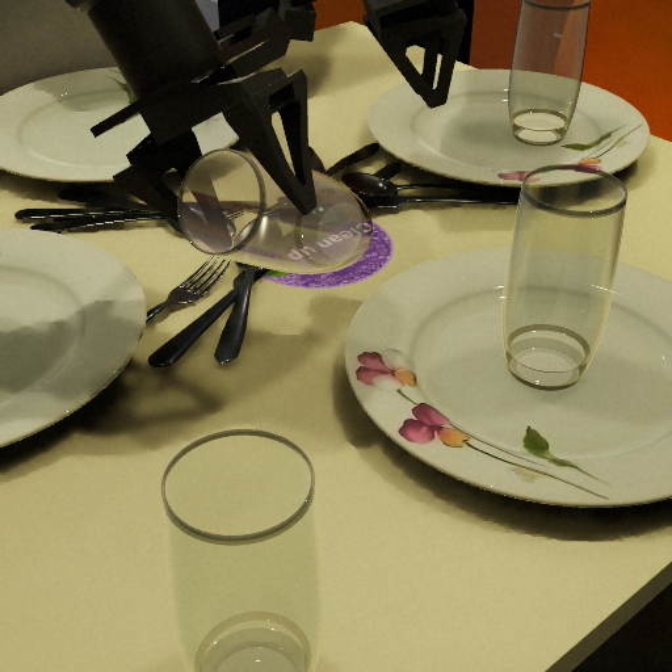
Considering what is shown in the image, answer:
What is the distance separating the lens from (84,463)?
579mm

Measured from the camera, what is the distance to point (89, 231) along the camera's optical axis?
2.644 feet

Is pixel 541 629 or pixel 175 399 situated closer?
pixel 541 629

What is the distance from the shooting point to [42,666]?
465 millimetres

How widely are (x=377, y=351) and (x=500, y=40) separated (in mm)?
1699

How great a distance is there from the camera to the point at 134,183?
555mm

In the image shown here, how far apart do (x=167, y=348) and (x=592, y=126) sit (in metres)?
0.52

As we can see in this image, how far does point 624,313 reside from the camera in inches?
26.97

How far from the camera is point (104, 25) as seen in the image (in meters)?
0.52

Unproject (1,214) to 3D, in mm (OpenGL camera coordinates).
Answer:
(-291, 106, -829)

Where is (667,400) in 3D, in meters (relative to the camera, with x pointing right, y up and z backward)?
(0.213, -0.042, -0.613)

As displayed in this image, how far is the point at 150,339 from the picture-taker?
2.238ft

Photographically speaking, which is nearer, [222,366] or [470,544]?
[470,544]

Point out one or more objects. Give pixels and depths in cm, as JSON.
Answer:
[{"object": "steel spoon", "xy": [365, 183], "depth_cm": 86.2}]

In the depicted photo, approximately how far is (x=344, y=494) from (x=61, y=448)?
0.18 meters

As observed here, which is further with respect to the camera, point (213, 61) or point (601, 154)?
point (601, 154)

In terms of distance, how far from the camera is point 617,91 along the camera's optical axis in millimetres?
1360

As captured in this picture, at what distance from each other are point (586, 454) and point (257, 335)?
0.810 ft
